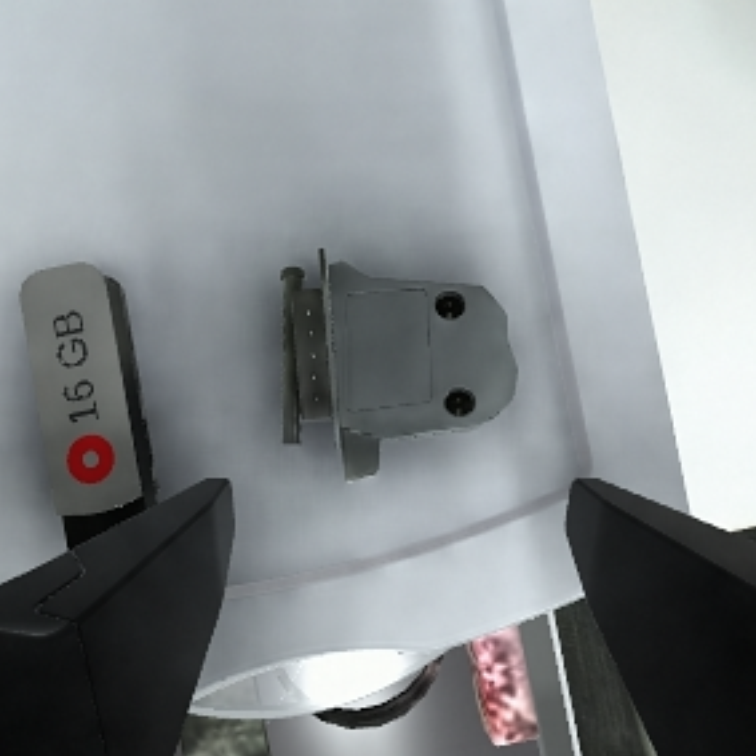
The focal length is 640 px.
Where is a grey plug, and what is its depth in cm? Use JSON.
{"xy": [410, 367], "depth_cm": 12.2}
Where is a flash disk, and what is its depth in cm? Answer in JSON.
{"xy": [102, 391], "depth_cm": 12.4}
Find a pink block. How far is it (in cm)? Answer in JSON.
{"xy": [511, 695], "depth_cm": 22.5}
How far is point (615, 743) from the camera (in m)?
1.167
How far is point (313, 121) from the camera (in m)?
0.139
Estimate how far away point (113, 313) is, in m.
0.127
